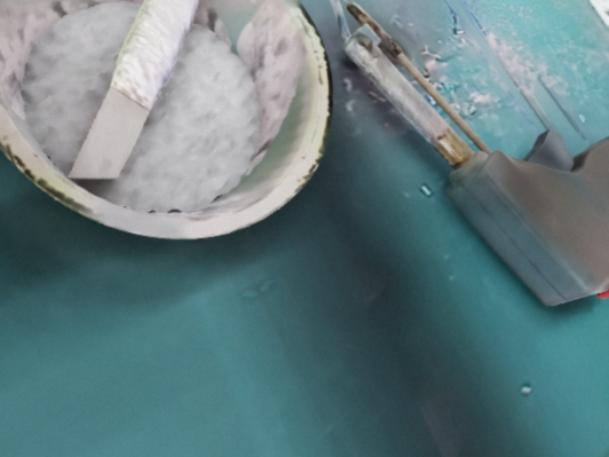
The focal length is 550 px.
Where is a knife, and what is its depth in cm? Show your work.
Position in the image: (155, 33)
Edge pixels: (114, 69), (163, 90)
Span in pixels = √((163 − 114)² + (90 − 69)²) = 53 px
True span ≈ 2.0 cm
Distance = focal length × true span / span in pixels = 550 × 2.0 / 53 = 20.8 cm
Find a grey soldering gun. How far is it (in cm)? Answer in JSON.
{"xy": [551, 249], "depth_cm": 25.4}
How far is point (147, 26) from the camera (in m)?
0.212
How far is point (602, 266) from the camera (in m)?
0.263
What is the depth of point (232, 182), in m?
0.230
